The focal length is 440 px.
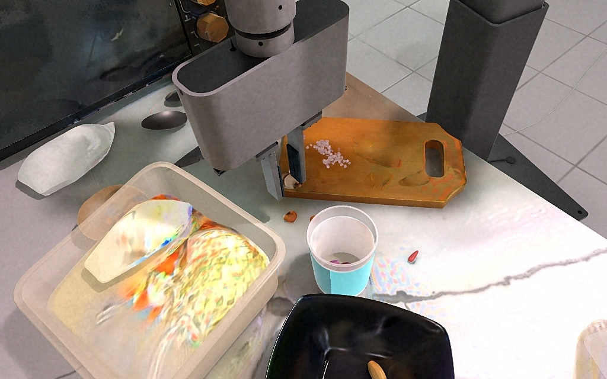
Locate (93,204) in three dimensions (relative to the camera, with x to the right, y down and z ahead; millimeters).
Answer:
(-235, 17, 492)

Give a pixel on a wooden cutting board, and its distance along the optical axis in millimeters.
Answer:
(391,182), 536 millimeters

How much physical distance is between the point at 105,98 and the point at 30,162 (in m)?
0.137

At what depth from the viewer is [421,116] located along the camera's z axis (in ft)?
4.965

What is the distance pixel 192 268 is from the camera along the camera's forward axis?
1.383ft

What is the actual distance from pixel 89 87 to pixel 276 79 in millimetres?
381

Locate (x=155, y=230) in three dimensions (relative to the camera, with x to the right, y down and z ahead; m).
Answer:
(-0.146, 0.041, 0.432)

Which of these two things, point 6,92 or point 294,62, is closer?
point 294,62

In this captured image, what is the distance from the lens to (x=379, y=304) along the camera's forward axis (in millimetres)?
392

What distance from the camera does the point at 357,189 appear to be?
0.533m

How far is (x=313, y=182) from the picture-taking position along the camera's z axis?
0.544m

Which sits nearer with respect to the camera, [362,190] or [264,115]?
[264,115]

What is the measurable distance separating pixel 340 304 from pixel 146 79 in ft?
1.517

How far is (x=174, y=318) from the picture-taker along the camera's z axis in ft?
1.308

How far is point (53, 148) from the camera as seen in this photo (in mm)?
567

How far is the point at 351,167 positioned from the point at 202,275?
237mm

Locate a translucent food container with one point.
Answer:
[41, 287]

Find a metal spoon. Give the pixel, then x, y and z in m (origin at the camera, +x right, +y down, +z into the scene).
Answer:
[173, 117], at (-0.193, -0.107, 0.650)

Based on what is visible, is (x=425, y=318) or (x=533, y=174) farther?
(x=533, y=174)

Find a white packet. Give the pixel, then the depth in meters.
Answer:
(71,163), 0.570 meters

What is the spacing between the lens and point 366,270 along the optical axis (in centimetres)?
42.0

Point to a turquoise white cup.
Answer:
[329,230]
